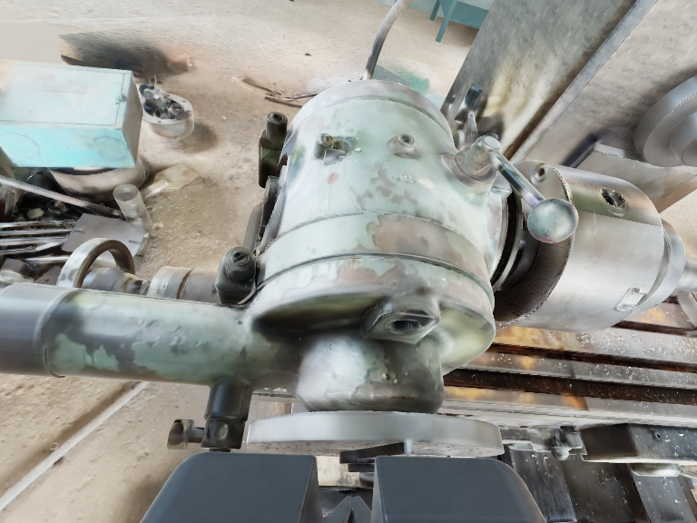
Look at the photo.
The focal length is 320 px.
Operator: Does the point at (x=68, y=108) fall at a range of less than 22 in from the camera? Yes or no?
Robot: No.
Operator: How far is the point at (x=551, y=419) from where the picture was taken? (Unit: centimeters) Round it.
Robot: 43
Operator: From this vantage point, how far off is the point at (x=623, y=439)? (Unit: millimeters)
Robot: 431
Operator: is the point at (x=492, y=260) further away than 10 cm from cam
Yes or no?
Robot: Yes.
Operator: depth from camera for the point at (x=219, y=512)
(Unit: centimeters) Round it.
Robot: 4
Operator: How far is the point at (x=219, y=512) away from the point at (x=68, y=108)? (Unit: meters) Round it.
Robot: 1.84
